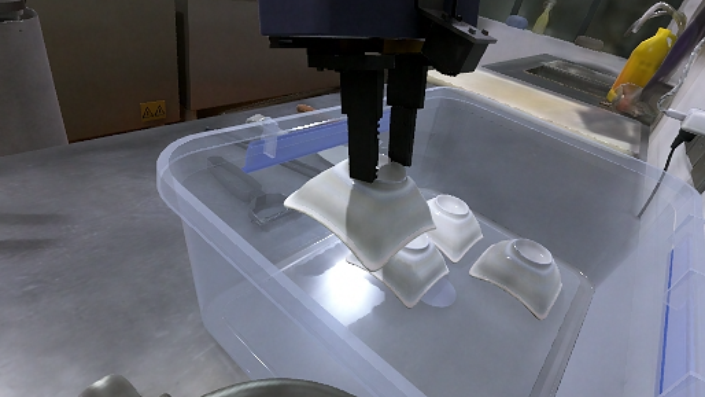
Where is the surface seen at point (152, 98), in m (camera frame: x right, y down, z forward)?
(-0.962, -0.483, 1.836)

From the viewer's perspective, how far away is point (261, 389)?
122mm

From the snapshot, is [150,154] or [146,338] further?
[150,154]

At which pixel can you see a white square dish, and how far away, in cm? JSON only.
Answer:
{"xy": [357, 205], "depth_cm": 22.4}

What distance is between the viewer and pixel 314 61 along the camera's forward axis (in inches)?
7.51

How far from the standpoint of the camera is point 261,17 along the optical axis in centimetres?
16.5

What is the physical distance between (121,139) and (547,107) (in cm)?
101.8

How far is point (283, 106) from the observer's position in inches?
27.46

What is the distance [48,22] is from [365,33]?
1758 mm

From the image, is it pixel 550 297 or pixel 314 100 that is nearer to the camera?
pixel 550 297

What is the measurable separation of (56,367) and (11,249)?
13.1 centimetres

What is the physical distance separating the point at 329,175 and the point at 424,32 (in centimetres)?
9.7

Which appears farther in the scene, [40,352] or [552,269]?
[552,269]

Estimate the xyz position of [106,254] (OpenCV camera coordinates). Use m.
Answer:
(-0.211, 0.048, 0.324)

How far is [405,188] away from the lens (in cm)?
23.7

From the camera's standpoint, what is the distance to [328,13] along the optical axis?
14.5 centimetres

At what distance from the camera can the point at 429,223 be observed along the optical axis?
0.851ft

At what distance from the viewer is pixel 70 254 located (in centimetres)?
31.6
